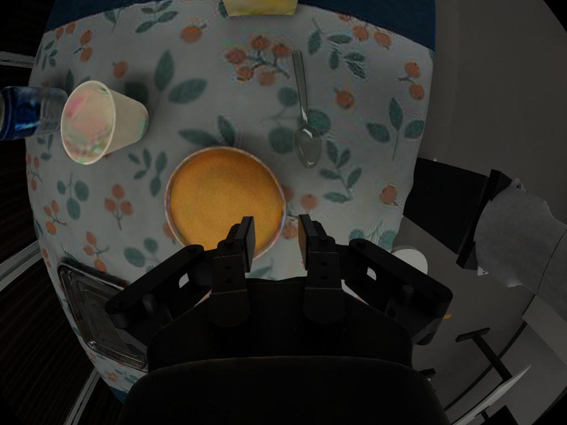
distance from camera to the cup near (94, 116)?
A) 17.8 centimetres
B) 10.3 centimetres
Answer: A)
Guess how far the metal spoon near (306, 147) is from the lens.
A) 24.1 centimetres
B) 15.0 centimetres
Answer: A)
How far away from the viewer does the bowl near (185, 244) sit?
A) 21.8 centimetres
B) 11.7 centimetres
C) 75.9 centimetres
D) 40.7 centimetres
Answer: A)
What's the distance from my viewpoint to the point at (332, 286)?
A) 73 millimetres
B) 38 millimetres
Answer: A)
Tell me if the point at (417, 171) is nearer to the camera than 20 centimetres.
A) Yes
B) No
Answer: B)
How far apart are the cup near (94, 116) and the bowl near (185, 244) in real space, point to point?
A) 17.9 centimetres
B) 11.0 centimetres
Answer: A)
